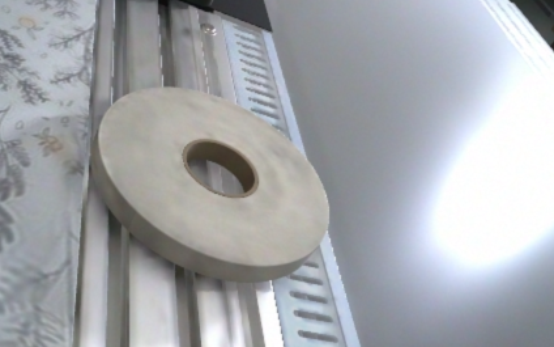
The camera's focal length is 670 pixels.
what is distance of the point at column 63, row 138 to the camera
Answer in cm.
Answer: Approximately 31.6 centimeters.
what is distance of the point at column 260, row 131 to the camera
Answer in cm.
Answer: Approximately 37.3 centimeters.
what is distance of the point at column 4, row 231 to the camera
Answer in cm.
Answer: Approximately 26.1 centimeters.
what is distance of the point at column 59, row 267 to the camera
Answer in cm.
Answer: Approximately 26.1 centimeters.
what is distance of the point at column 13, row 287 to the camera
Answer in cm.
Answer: Approximately 24.5 centimeters.
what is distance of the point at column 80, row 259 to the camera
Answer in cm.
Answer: Approximately 27.5 centimeters.
